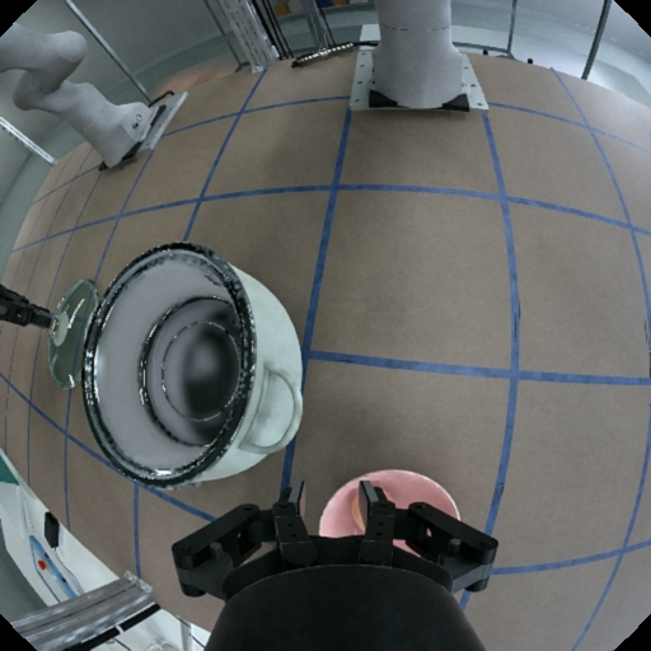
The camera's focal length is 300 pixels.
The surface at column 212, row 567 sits 0.086 metres from the camera.
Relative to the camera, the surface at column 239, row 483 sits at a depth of 0.325 metres.
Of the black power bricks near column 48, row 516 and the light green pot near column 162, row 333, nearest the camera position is the light green pot.
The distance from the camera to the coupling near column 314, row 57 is 0.498 metres.
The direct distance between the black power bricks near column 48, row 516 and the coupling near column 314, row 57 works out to 1.378 metres.
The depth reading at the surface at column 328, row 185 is 0.403 metres.
